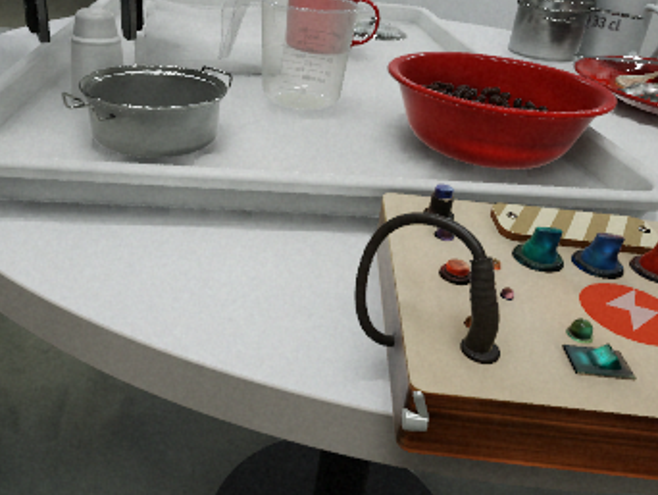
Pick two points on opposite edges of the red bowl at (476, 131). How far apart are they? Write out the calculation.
True span ≈ 12.6 cm
Edges: (402, 98), (588, 125)
Span in the image = √((588 - 402)² + (125 - 98)²) = 188 px
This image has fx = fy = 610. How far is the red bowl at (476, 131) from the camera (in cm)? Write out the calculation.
Depth = focal length · true span / span in the image = 610 · 12.6 / 188 = 40.9 cm
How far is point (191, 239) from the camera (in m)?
0.326
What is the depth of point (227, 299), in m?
0.282
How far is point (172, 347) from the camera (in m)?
0.250
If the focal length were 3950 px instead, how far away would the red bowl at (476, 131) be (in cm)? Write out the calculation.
Depth = focal length · true span / span in the image = 3950 · 12.6 / 188 = 264.7 cm
